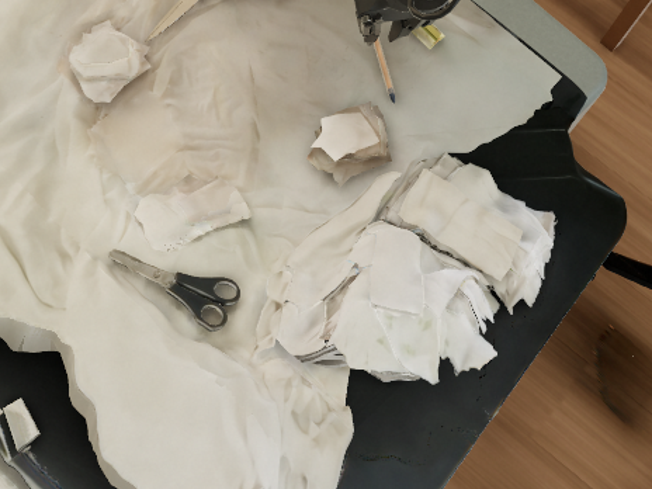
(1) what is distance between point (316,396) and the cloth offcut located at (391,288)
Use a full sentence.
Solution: The 3D distance between point (316,396) and the cloth offcut located at (391,288) comes to 0.120 metres.
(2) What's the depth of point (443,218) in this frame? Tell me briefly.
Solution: Point (443,218) appears at a camera distance of 0.821 metres.
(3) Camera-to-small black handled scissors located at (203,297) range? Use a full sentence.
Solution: The estimated depth of the small black handled scissors located at (203,297) from the camera is 0.778 metres.
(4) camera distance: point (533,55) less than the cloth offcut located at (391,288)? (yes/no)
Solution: no
